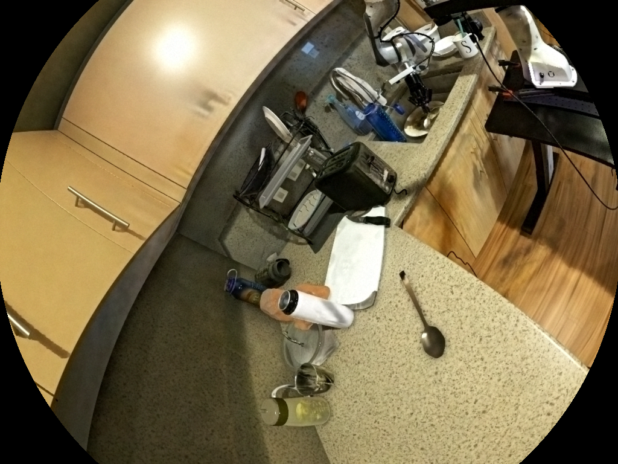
### Judging from the image, how far is the white flask at x=306, y=304 from the shiny metal cup at x=308, y=383? Answer in a sentence.
They're about 0.286 m apart.

### For this image, determine the depth of the white cutting board at x=363, y=242. Tell me briefly.
0.700 m from the camera.

### Find the distance between the shiny metal cup at x=308, y=383 and the camera. Answer in a sentence.
The shiny metal cup at x=308, y=383 sits about 0.549 m away.

### How far into the scene is the black dish rack at x=322, y=205, counting from the camera? Answer in a sentence.
The camera is 1.005 m from the black dish rack at x=322, y=205.

### What depth would a depth sensor at the camera report for the clear cylindrical container at x=307, y=415? Tell me briefly.
0.420 m from the camera.

### What's the camera's distance to the white flask at x=306, y=304? Tell me briefly.
Roughly 0.513 m.

### Checking: how far is the blue water bottle at x=387, y=127 from my camera right now? Tell me briefly.
0.906 m from the camera.

